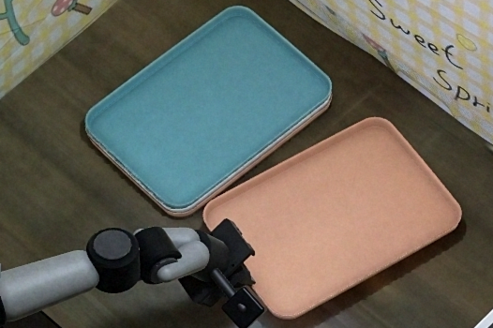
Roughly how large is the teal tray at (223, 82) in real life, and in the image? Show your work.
Real size: about 30.5 cm
Edge pixels: (125, 168), (290, 42)
Apparent size = sqrt((290 - 125)^2 + (168 - 42)^2) = 208 px
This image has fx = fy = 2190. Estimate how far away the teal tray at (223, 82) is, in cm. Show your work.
Depth = focal length * real size / apparent size = 2190 * 30.5 / 208 = 321.1 cm
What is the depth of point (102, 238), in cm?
267.7
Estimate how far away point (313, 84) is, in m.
3.100
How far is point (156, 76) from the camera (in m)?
3.112
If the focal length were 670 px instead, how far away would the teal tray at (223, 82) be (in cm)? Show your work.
Depth = focal length * real size / apparent size = 670 * 30.5 / 208 = 98.2 cm
